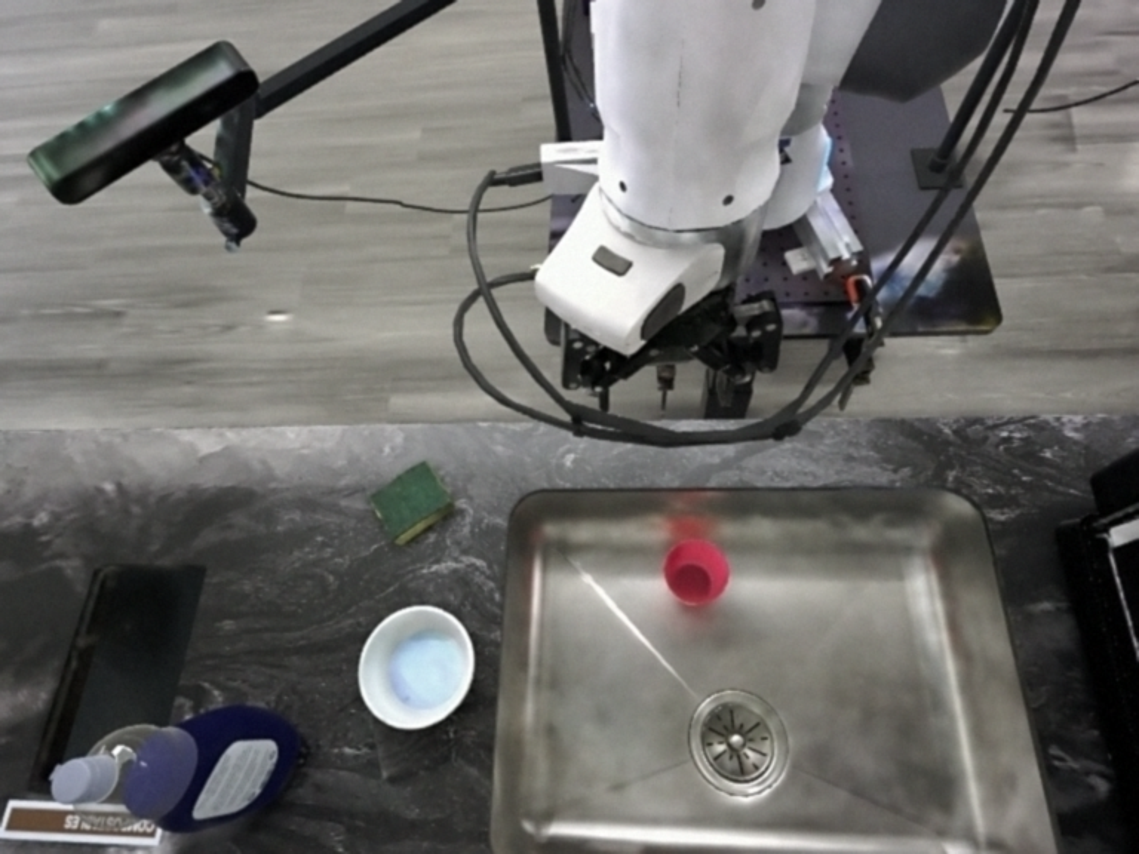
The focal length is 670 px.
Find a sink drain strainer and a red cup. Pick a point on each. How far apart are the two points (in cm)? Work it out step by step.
Sink drain strainer: at (733, 740), depth: about 80.7 cm
Red cup: at (697, 559), depth: about 87.3 cm
Offset in the image plane: about 20.7 cm
Depth offset = 87.3 - 80.7 = 6.6 cm
Distance = sqrt(offset in the image plane^2 + depth offset^2) = sqrt(20.7^2 + 6.6^2) = 21.7 cm
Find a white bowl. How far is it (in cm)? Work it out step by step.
Location: (436, 669)
Opposite edges: (372, 711), (459, 624)
Span in pixels = sqrt((459 - 372)^2 + (711 - 624)^2) = 123 px
Real span: about 11.8 cm
Depth = focal length * real span / span in pixels = 670 * 11.8 / 123 = 64.3 cm
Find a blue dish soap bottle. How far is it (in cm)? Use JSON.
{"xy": [152, 764], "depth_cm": 49.7}
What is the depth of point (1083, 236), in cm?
186.0
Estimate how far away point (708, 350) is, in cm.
44.1
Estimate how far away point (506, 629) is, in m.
0.784
